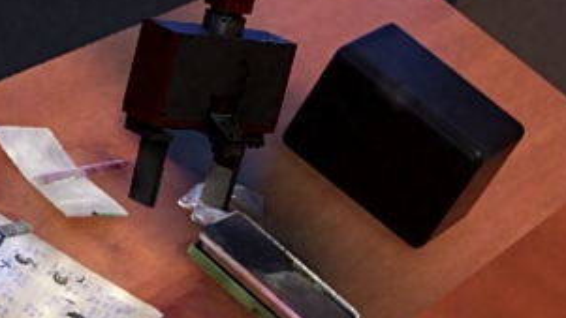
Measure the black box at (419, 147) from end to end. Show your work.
Actual span: about 21.8 cm
Edge pixels: (322, 71), (481, 197)
Apparent span = sqrt((481 - 322)^2 + (197 - 71)^2) = 203 px
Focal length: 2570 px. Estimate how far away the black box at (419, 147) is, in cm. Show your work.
Depth = focal length * actual span / apparent span = 2570 * 21.8 / 203 = 276.0 cm
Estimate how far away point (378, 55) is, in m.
2.619
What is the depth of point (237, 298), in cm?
239.1
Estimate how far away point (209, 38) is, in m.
2.199
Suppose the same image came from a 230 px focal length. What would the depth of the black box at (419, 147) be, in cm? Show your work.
Depth = focal length * actual span / apparent span = 230 * 21.8 / 203 = 24.7 cm
